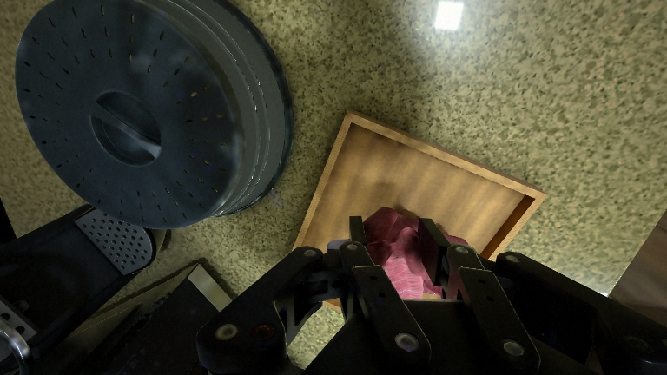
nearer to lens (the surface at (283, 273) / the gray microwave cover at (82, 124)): surface at (283, 273)
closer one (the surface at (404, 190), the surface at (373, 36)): surface at (373, 36)
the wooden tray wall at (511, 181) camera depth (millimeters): 287
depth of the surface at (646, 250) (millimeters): 658
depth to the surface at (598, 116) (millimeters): 276
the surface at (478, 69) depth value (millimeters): 273
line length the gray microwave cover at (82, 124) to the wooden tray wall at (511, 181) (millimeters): 411
